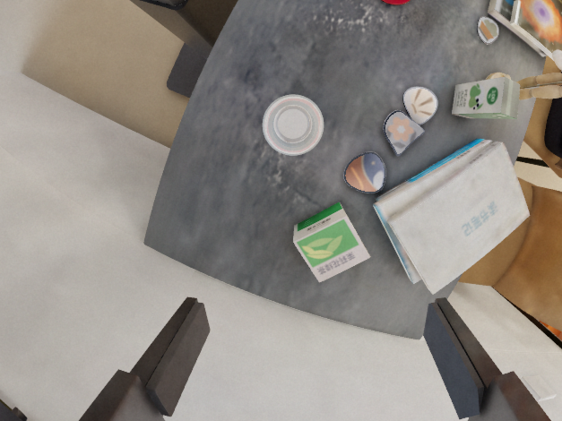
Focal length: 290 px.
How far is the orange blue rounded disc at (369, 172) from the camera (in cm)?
47.2
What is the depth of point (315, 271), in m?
0.403
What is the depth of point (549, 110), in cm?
76.3
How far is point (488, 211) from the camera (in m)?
0.404
